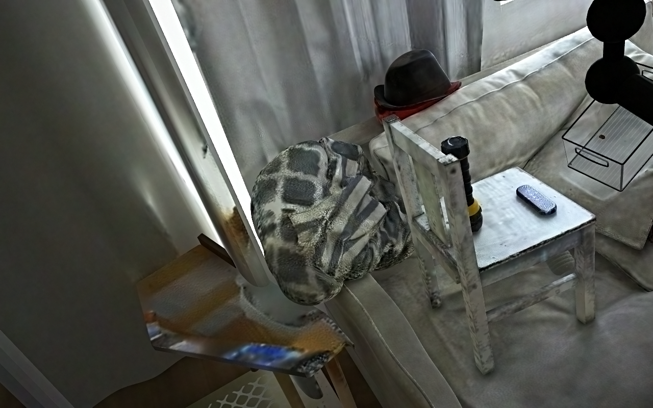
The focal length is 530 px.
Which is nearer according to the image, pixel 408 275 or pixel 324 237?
pixel 324 237

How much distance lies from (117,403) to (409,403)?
126.7 centimetres

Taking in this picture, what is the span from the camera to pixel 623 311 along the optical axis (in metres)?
1.129

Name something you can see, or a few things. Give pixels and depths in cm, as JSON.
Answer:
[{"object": "black hat", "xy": [413, 74], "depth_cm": 137.4}, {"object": "patterned cloth", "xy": [349, 219], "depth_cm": 121.6}, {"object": "white chair", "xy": [512, 223], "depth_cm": 108.3}]

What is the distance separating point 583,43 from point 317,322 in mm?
1043

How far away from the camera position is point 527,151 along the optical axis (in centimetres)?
142.2

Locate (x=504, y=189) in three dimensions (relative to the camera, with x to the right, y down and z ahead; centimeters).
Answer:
(40.1, -3.3, 118.8)

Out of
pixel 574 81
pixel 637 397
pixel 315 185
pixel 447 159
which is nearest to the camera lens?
pixel 447 159

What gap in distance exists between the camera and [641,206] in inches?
47.93

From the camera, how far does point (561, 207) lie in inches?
42.70

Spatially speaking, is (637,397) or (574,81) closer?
(637,397)

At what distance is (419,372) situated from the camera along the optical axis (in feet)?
3.195

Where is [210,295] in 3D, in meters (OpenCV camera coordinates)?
(-0.294, 0.232, 1.346)

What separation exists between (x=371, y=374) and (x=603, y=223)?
26.26 inches

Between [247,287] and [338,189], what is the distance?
13.66 inches

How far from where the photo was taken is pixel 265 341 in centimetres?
117.4

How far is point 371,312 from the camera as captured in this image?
3.639 feet

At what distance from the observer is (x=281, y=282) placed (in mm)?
1107
